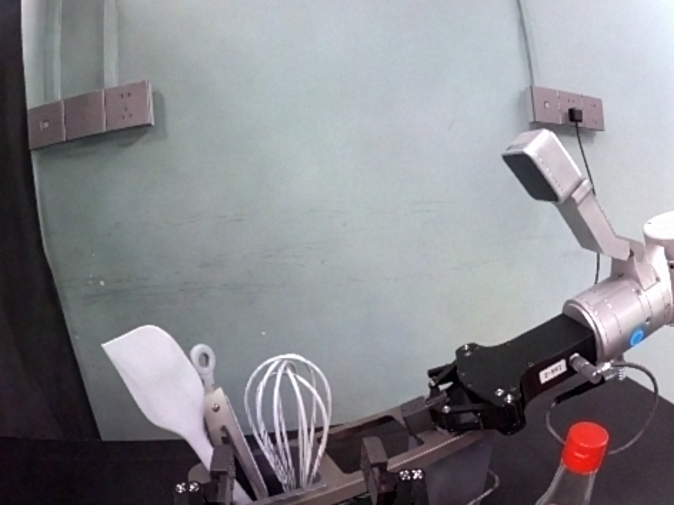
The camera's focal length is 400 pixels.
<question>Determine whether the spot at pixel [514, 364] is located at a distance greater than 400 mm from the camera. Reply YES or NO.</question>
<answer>NO</answer>
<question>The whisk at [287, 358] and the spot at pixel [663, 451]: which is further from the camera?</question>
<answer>the spot at pixel [663, 451]</answer>
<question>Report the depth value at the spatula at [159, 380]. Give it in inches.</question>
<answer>about 8 in</answer>
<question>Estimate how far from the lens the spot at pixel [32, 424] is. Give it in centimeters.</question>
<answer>about 61 cm</answer>
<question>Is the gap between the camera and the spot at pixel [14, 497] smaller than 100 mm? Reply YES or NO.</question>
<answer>NO</answer>
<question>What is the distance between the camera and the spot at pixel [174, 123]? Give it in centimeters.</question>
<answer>about 68 cm</answer>
